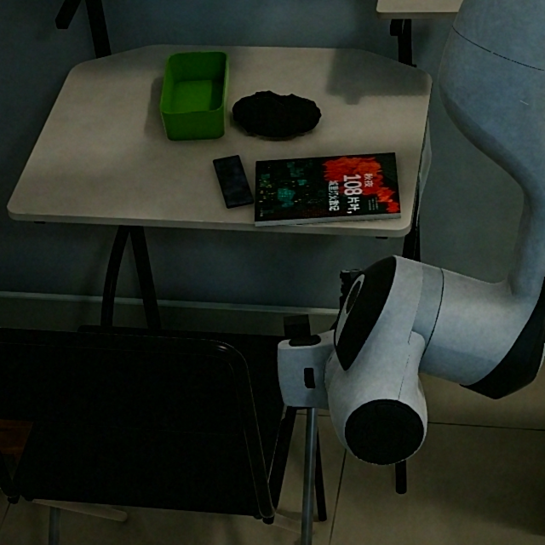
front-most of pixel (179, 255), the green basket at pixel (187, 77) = the green basket at pixel (187, 77)
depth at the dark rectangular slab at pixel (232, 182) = 2.24 meters
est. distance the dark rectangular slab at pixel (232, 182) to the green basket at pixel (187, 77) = 0.30 meters
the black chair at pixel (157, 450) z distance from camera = 2.20 meters
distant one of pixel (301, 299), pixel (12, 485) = pixel (301, 299)
